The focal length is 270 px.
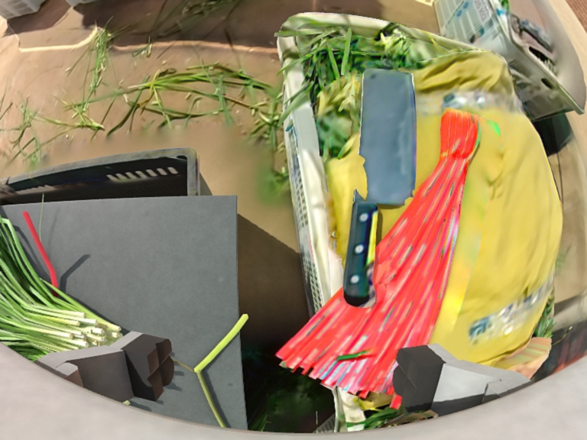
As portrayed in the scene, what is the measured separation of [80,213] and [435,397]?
40.8 cm

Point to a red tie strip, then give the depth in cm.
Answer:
(26, 213), 21.1 cm

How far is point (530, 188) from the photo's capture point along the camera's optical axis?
10.78 inches

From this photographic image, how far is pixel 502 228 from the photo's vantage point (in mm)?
260

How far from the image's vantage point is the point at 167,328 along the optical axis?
29.0 centimetres

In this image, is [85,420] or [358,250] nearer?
[85,420]

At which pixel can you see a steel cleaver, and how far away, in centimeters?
(392, 119), 28.3 centimeters

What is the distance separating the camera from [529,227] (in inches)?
10.52

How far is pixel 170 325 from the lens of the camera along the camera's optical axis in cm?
29.1

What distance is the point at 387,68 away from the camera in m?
0.30

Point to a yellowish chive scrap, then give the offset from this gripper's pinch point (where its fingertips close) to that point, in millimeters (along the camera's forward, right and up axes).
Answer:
[215,353], offset (211, -93, -115)

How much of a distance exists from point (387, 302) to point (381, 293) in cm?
1.1

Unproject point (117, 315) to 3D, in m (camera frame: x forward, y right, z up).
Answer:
(0.280, -0.230, -0.125)

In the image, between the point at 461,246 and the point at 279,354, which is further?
the point at 279,354

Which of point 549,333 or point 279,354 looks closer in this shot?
point 279,354

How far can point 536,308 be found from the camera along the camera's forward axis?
0.27 metres

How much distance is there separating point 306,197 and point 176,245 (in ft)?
0.55

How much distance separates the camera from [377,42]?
321 millimetres

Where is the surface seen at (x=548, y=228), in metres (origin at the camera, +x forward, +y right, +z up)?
(0.287, 0.406, -0.014)

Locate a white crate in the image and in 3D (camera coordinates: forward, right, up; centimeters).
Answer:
[306, 176], at (29.1, 1.4, 4.8)

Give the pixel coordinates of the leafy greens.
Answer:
(339, 71)

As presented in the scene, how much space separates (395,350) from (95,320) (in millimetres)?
332
